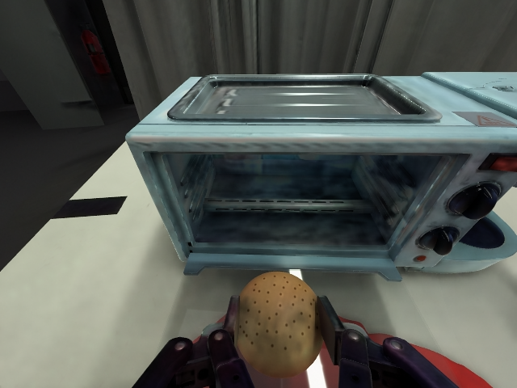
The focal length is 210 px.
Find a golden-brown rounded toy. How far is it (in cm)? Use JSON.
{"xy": [275, 305], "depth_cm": 14.7}
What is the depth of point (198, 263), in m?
0.251
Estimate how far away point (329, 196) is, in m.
0.338
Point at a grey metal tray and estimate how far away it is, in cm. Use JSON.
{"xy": [356, 101], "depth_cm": 22.9}
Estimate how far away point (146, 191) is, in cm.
42.7
